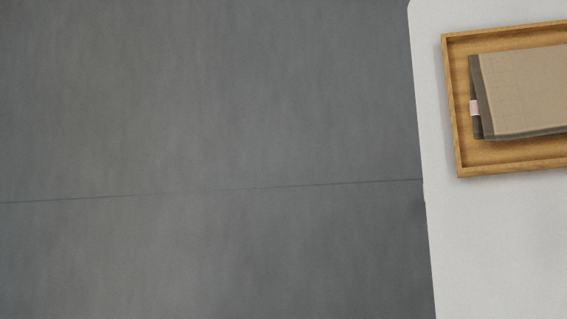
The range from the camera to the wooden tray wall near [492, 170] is 1.72 m.
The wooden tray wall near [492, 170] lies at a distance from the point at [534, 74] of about 0.19 m.
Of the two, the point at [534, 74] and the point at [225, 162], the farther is the point at [225, 162].
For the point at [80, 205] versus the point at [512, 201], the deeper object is the point at [80, 205].
